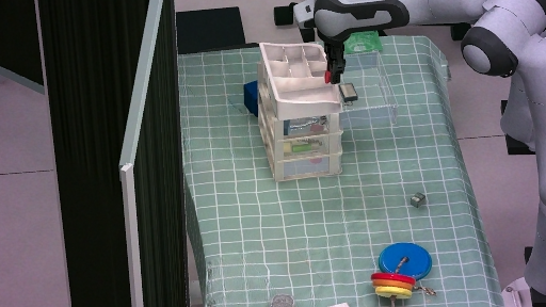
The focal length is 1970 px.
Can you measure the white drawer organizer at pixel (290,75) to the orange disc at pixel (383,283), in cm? 57 cm
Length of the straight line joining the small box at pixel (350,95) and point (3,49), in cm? 164 cm
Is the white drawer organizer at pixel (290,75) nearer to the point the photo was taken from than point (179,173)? nope
